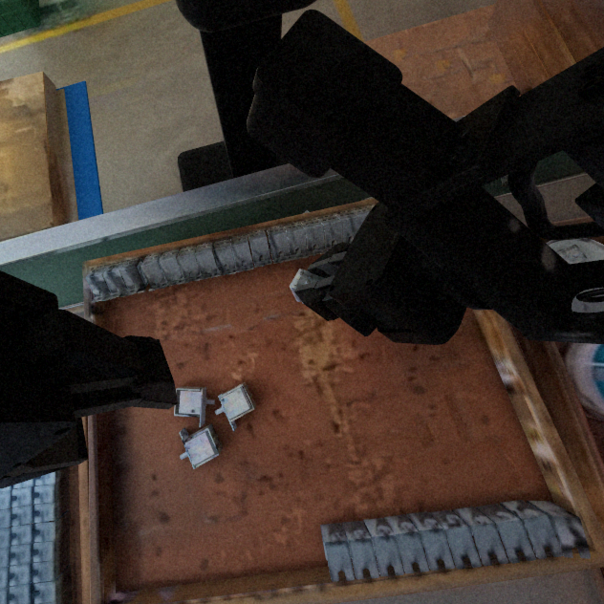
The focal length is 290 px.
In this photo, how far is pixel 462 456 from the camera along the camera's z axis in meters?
0.389

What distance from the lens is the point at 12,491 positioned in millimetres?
363

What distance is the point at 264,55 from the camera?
0.505m

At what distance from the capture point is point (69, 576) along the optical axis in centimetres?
39.0

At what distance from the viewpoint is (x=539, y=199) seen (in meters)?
0.142

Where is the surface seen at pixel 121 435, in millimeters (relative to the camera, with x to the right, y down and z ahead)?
(-234, 165, 341)

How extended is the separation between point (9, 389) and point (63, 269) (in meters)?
0.548

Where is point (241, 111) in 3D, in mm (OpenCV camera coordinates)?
(-152, -458, 617)

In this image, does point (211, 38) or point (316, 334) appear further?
point (211, 38)

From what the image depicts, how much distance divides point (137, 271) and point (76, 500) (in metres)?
0.366

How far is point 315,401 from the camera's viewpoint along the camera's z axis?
37.7cm

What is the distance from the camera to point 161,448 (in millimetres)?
346

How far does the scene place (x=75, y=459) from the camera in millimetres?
152

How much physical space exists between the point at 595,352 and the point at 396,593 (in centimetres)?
36.9

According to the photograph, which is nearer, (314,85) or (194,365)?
(314,85)

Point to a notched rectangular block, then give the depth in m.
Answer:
(532, 527), 0.356 m

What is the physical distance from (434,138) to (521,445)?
15.39 inches

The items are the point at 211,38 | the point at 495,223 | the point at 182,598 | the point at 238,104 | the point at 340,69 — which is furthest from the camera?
the point at 238,104
